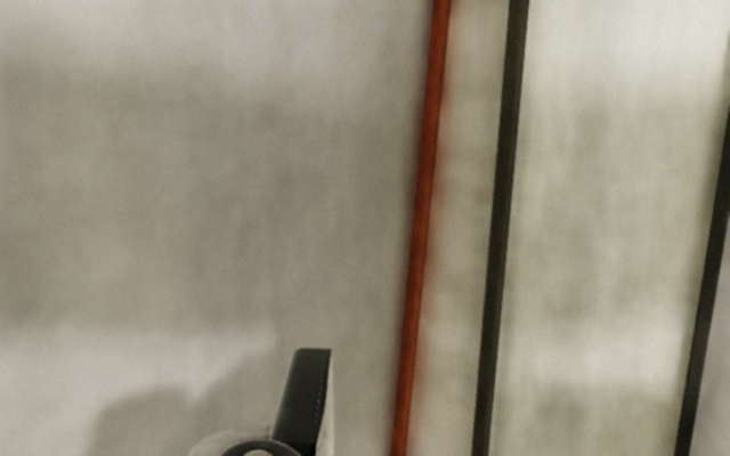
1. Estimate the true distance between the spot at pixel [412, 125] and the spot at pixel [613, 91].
7.8 cm
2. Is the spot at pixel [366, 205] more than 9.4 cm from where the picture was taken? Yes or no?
yes
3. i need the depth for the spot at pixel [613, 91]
16.0 cm
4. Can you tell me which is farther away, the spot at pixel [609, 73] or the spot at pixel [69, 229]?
the spot at pixel [609, 73]
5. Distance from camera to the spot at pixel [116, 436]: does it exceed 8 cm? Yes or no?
yes
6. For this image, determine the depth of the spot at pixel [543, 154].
17.0 cm
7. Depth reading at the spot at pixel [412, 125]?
22.9 cm
